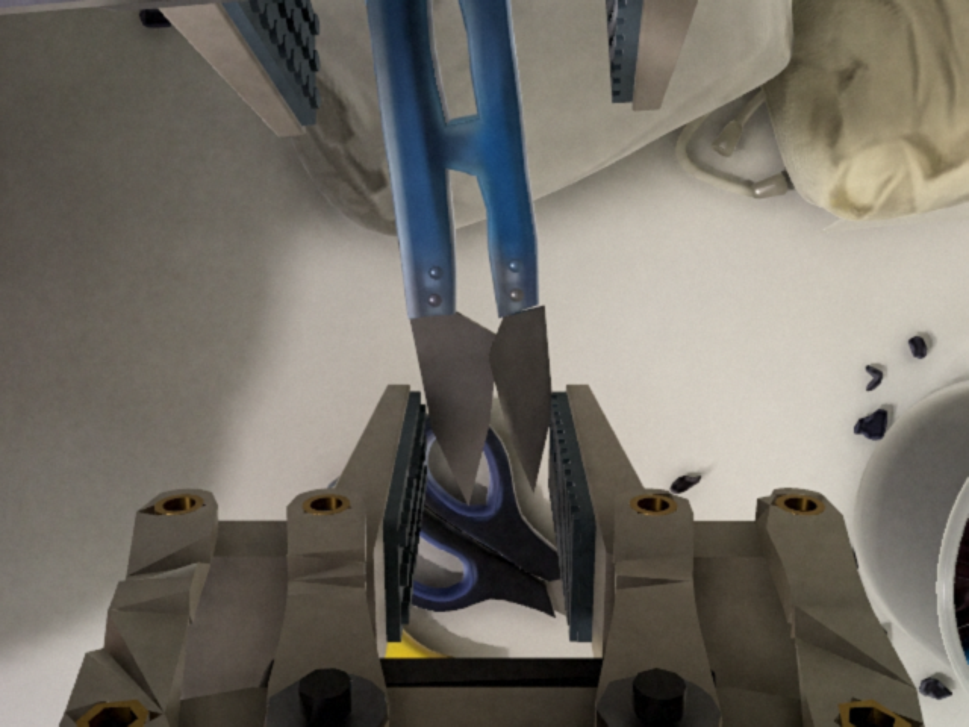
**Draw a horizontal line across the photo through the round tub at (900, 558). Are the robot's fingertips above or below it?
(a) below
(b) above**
(b)

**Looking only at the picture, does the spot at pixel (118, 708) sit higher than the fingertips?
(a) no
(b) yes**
(a)

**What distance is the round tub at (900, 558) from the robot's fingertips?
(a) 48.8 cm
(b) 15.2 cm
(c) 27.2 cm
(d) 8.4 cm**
(c)

